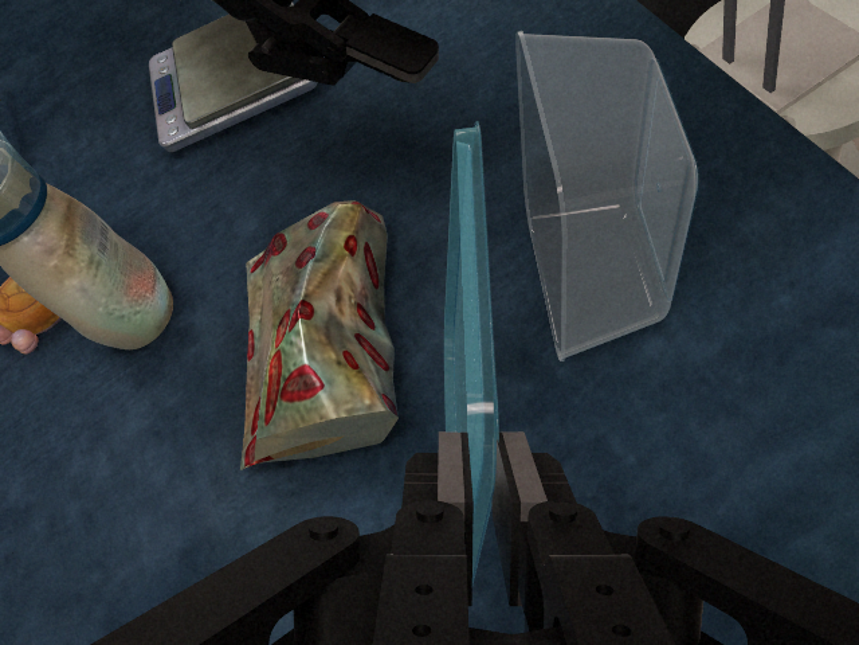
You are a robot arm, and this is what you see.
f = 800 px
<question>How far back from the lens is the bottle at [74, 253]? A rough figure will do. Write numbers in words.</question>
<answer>forty-two centimetres</answer>
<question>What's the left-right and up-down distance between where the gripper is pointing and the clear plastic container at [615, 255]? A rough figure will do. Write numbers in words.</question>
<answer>right by six centimetres and up by two centimetres</answer>
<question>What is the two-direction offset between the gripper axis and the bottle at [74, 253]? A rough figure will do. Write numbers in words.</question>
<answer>left by twenty centimetres and up by one centimetre</answer>
